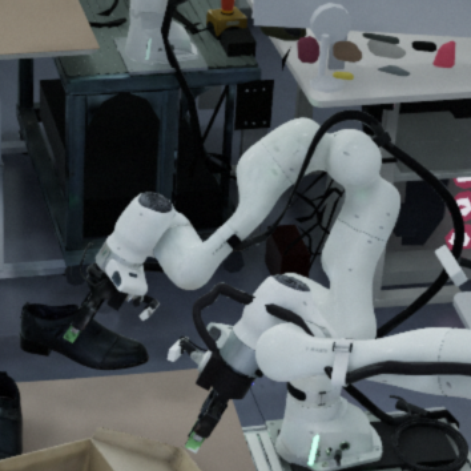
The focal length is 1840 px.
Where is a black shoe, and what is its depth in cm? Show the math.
Position in the image: (113, 349)
Edges: (20, 321), (147, 352)
Apparent span = √((147 - 20)² + (352 - 321)²) = 131 px
True span ≈ 27.0 cm
Depth = focal length × true span / apparent span = 1840 × 27.0 / 131 = 379.2 cm
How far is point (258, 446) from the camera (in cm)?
397.2
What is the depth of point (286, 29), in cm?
540.2
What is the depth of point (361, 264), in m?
3.665
